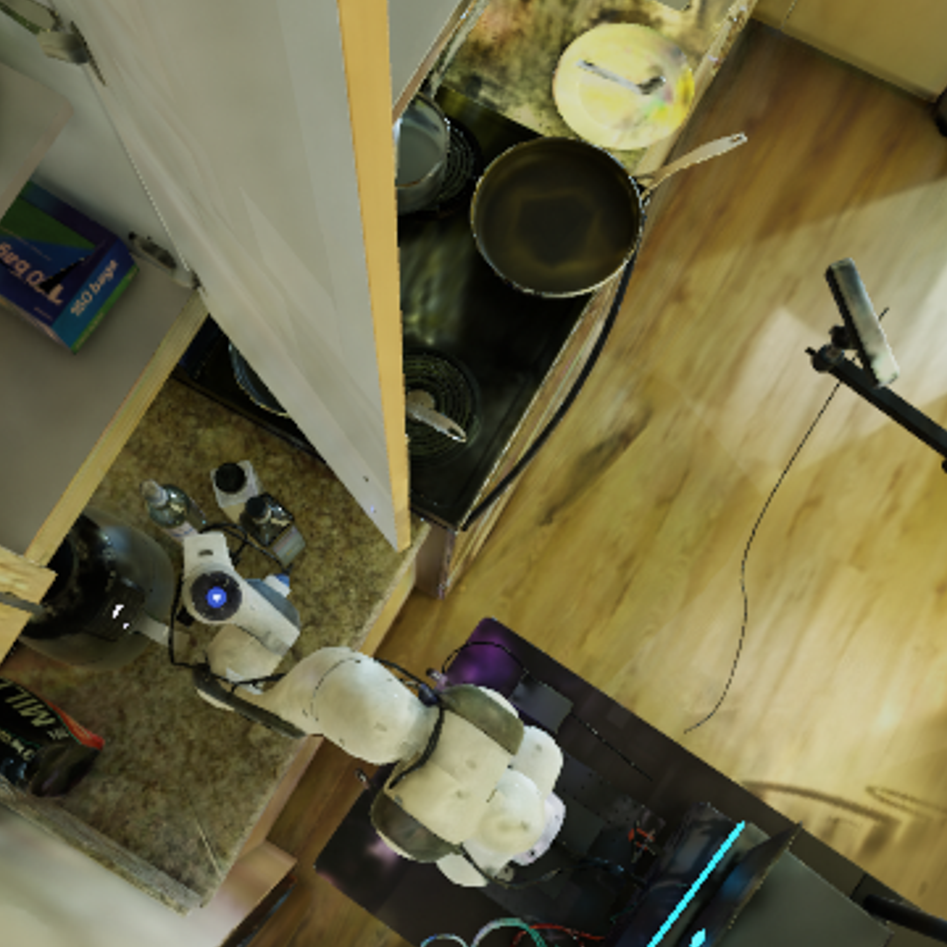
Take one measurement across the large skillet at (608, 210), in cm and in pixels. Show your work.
Real size ≈ 23.9 cm
Opposite edges: (608, 152), (610, 281)
Apparent size = sqrt((610 - 608)^2 + (281 - 152)^2) = 129 px
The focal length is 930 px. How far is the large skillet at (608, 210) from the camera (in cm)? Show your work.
Depth = focal length * real size / apparent size = 930 * 23.9 / 129 = 172.3 cm
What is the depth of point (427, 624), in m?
2.643
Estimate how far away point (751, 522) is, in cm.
264.6
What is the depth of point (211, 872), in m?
1.666
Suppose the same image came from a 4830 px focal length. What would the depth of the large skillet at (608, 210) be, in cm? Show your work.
Depth = focal length * real size / apparent size = 4830 * 23.9 / 129 = 894.9 cm
